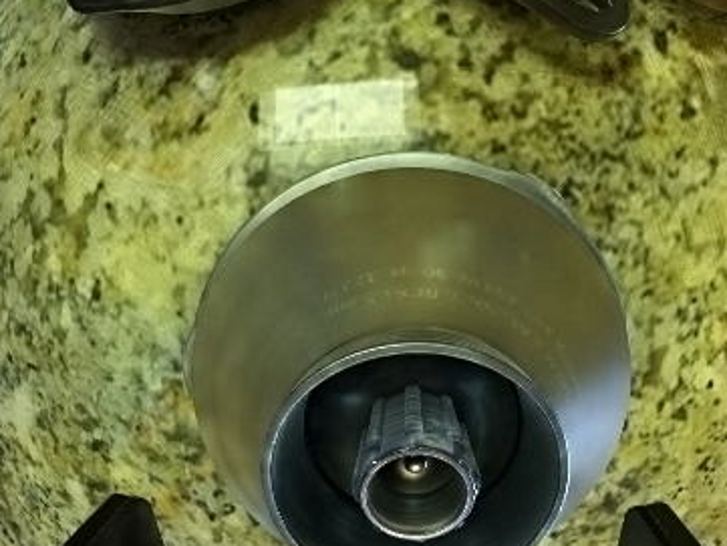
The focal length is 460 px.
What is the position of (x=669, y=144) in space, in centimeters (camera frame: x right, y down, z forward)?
(11.8, -4.7, 14.4)

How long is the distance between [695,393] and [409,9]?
192 millimetres

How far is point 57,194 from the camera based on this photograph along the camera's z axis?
170 millimetres

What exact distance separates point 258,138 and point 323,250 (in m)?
0.078

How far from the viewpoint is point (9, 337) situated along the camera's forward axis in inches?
7.01

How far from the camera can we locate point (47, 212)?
0.560ft

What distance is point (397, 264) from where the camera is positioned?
9.4 centimetres

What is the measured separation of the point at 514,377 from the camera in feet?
0.235

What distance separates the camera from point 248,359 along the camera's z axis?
100 mm

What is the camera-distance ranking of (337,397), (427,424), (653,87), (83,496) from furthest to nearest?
(83,496) > (653,87) > (337,397) > (427,424)

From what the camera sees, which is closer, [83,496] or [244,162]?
[244,162]

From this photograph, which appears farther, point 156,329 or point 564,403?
point 156,329

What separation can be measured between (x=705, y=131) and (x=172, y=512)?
0.908ft

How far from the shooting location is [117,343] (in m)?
0.171

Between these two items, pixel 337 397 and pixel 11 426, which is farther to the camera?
pixel 11 426

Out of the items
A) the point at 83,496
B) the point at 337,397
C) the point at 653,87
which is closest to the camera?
the point at 337,397

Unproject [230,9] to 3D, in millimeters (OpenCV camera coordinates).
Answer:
(-55, -102, 157)

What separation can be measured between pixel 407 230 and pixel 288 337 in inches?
1.35

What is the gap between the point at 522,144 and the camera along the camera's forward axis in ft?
0.493

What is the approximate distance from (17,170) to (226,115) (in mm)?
115

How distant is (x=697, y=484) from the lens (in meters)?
0.153

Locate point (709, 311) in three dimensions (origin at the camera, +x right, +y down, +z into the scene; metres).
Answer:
(0.137, 0.020, 0.147)

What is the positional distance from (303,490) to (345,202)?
67mm
